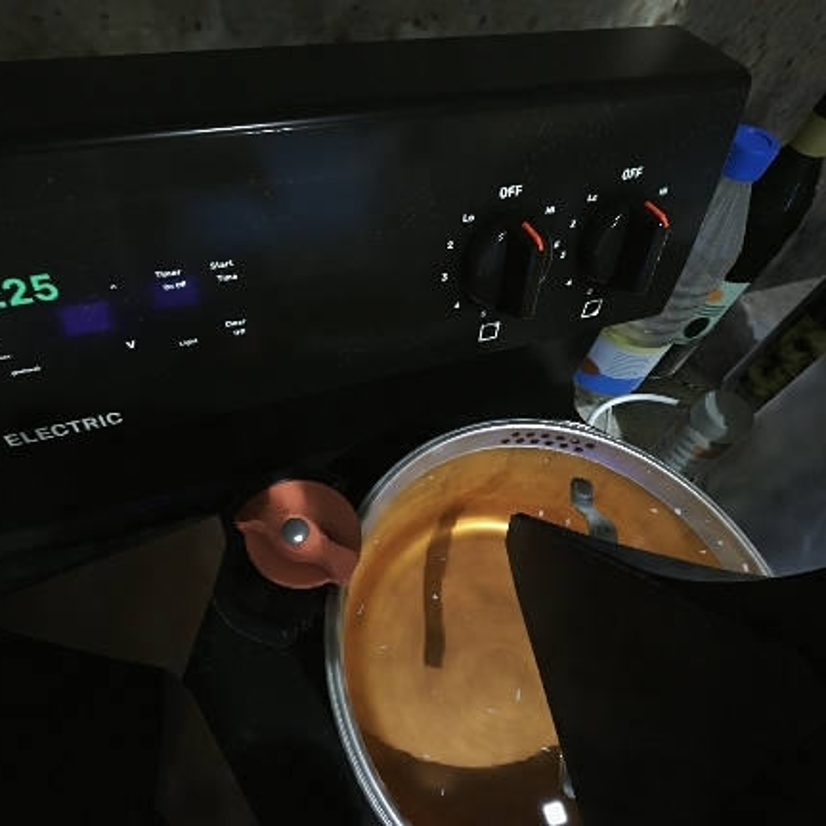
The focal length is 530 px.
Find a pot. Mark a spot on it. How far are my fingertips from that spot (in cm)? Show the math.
Where the fingertips would meet: pixel (365, 527), depth ≈ 13.5 cm
Pot: pixel (308, 543), depth ≈ 23.4 cm
Forward = object depth - fingertip depth = 23.4 - 13.5 = 9.9 cm
Right of the fingertips ≈ -2.9 cm
Down from the fingertips ≈ 2.9 cm
Distance = sqrt(forward^2 + right^2 + down^2) = sqrt(9.9^2 + (-2.9)^2 + 2.9^2) = 10.7 cm
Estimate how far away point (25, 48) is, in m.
0.250
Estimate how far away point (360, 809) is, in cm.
32.0
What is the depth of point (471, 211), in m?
0.260
